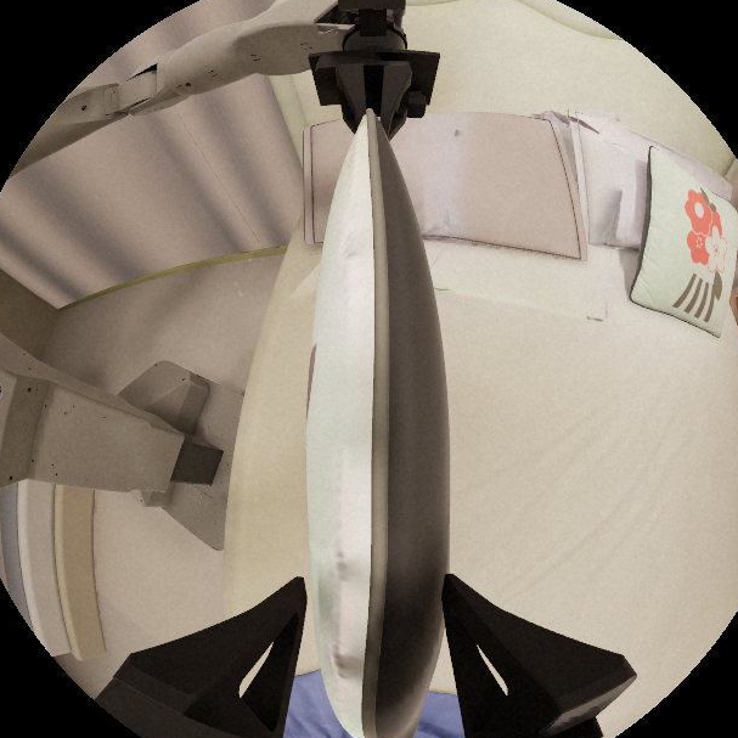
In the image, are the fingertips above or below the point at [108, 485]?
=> below
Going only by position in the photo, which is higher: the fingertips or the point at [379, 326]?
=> the point at [379, 326]
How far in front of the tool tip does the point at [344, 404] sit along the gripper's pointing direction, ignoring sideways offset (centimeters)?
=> 1.4 cm
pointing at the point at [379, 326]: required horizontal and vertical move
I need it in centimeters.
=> 0.2 cm right and 9.8 cm up
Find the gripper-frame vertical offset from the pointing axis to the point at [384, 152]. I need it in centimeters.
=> 20.1 cm up
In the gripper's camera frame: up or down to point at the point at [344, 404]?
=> up
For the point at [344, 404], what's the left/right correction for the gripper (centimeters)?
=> 1.0 cm left
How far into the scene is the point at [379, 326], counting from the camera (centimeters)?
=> 9.8 cm
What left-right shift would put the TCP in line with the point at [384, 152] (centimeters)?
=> 0.5 cm right
